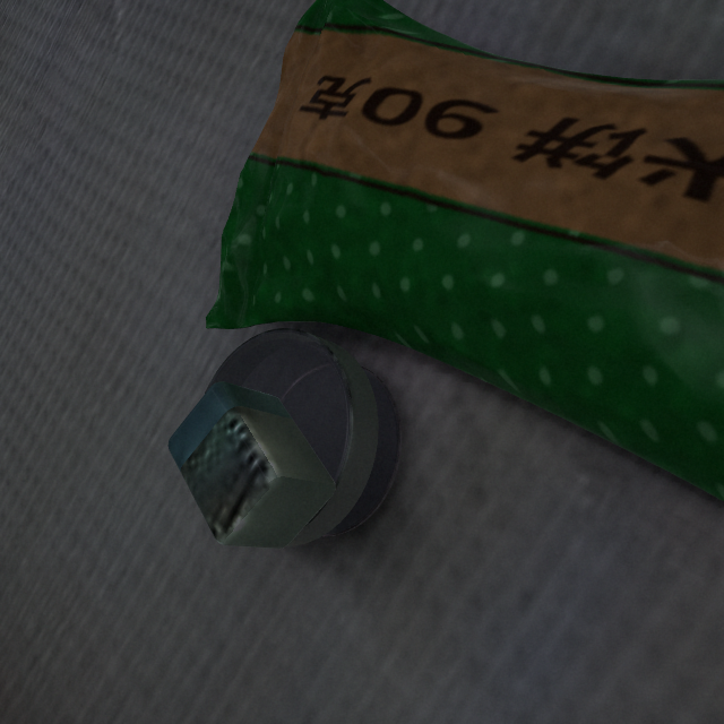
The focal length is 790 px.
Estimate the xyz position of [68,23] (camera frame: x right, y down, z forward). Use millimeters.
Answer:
(-148, -171, 398)

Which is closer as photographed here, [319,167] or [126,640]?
[319,167]

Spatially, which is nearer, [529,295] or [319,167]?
[529,295]

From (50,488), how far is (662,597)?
0.784 feet

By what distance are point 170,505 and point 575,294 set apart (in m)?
0.168

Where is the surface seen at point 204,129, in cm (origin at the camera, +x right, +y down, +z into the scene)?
(-6.2, -9.1, 31.0)

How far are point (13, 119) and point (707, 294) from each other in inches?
14.90

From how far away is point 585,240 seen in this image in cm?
15.8

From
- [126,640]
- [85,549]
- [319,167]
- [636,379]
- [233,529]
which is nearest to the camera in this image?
[636,379]

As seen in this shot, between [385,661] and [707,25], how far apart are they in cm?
18.0

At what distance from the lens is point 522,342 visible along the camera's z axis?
6.69 inches

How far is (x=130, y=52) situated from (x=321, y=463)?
0.816 feet

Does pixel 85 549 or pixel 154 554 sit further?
pixel 85 549

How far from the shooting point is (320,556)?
227 millimetres

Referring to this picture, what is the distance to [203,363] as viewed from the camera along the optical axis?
278 mm

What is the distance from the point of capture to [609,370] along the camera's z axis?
0.157 m

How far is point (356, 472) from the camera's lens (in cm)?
19.8

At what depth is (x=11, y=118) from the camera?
41.1cm

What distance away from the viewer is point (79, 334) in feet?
1.077

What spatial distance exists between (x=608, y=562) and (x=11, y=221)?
0.328 m

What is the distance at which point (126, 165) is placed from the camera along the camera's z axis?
1.104 ft

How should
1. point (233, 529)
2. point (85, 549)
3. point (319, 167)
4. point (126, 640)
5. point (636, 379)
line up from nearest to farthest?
point (636, 379)
point (233, 529)
point (319, 167)
point (126, 640)
point (85, 549)

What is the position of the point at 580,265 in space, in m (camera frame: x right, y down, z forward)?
(0.044, -0.019, 0.158)
